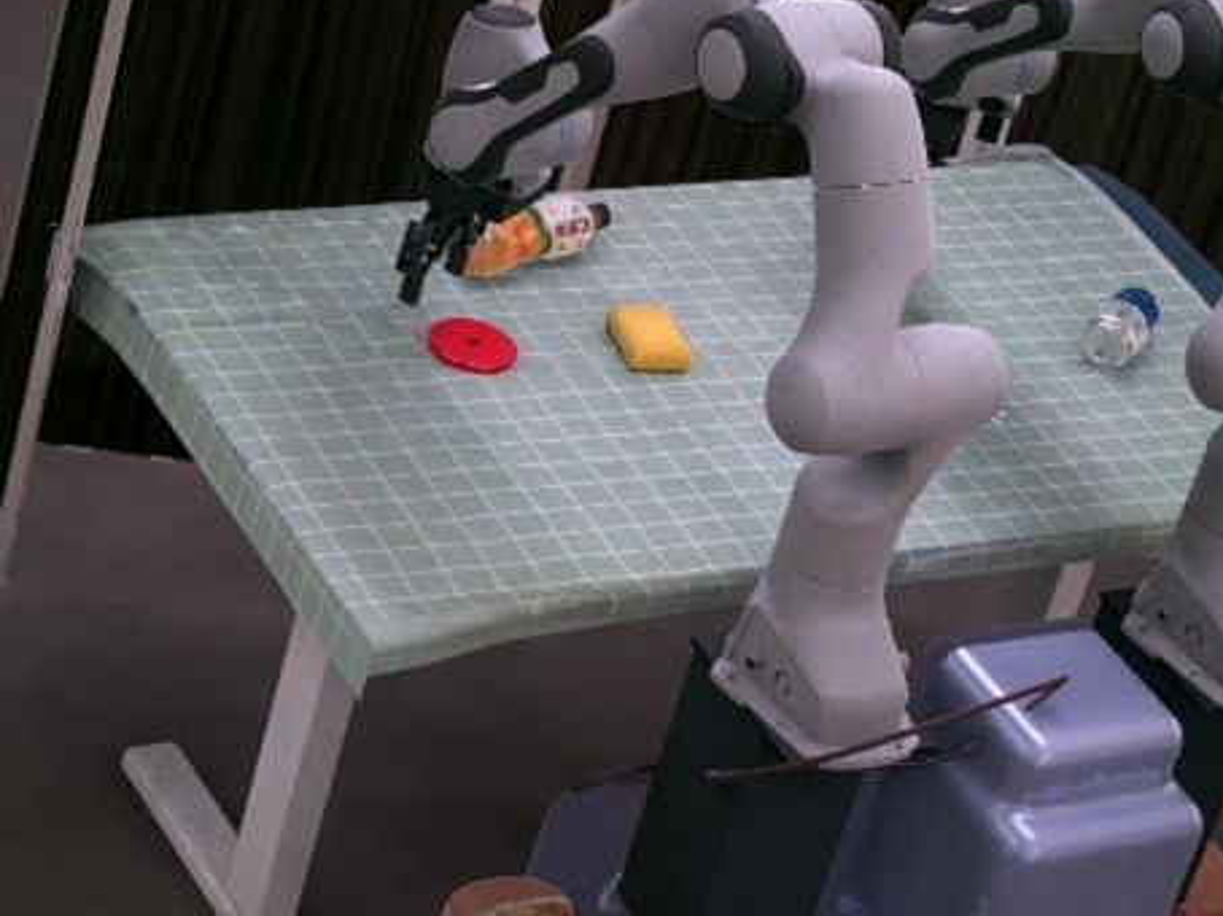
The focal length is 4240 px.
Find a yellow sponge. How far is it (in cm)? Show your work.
Pixel: (639, 343)
Endpoints: (612, 340), (683, 340)
Size in pixels = 683 - 612 = 71 px
Physical size ≈ 7.7 cm
Depth = focal length · physical size / size in pixels = 4240 · 7.7 / 71 = 459.8 cm
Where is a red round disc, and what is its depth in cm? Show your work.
Pixel: (480, 346)
Endpoints: (428, 346), (516, 346)
Size in pixels = 516 - 428 = 88 px
Physical size ≈ 9.8 cm
Depth = focal length · physical size / size in pixels = 4240 · 9.8 / 88 = 472.2 cm
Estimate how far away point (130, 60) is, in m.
4.834
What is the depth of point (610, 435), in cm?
442.4
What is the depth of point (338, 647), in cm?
406.2
